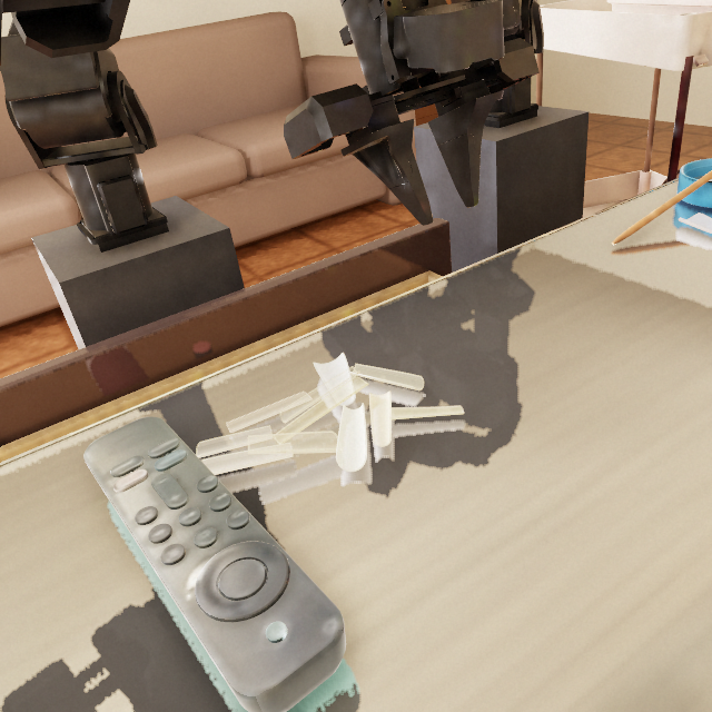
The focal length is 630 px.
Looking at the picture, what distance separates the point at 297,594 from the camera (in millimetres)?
183

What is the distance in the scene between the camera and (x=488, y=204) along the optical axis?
2.278 feet

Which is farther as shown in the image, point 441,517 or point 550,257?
point 550,257

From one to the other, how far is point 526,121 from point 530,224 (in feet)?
0.37

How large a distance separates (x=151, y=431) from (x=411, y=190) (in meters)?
0.26

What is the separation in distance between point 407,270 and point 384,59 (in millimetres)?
192

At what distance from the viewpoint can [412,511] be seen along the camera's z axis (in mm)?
231

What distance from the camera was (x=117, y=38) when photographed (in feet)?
0.95

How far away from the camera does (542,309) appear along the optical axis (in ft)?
1.13

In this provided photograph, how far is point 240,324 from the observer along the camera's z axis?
486 millimetres

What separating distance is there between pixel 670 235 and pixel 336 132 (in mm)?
222

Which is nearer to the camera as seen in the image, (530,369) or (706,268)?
(530,369)

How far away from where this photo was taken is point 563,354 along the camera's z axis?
305 millimetres

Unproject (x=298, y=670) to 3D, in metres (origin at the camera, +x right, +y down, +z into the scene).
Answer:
(-0.015, 0.082, 0.163)

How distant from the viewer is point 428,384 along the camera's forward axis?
11.73 inches

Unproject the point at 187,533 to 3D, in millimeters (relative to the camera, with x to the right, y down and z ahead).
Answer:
(-56, 59, 209)

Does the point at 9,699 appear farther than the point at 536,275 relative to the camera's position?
No
